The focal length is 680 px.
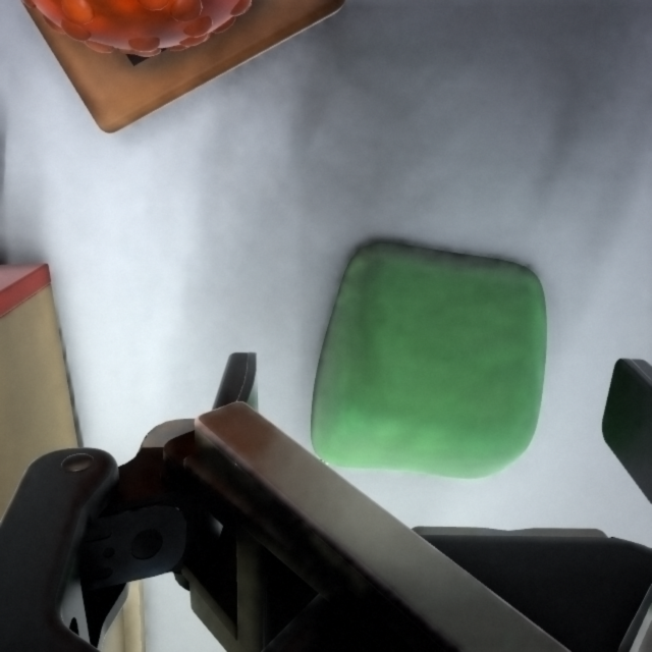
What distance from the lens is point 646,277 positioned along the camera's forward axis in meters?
0.28

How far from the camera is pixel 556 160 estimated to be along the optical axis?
0.26m

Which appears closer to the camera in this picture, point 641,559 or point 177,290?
point 641,559

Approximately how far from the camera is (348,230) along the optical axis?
26.8 centimetres

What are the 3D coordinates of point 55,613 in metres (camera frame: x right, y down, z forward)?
(-0.032, 0.034, 0.080)

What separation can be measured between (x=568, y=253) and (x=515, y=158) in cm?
4.5

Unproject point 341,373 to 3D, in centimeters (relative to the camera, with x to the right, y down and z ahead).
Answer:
(0.6, 1.7, 24.5)

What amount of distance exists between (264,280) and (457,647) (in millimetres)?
218

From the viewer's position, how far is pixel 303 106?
25.0cm

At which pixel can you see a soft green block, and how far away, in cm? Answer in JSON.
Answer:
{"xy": [474, 331], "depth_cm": 24.8}

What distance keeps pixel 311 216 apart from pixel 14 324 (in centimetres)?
11.6

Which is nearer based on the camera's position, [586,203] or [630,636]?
[630,636]

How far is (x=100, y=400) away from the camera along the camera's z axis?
0.30 meters

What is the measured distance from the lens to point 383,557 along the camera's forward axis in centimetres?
7.9

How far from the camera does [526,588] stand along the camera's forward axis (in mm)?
89

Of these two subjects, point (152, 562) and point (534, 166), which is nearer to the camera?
point (152, 562)

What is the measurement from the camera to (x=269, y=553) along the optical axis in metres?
0.09
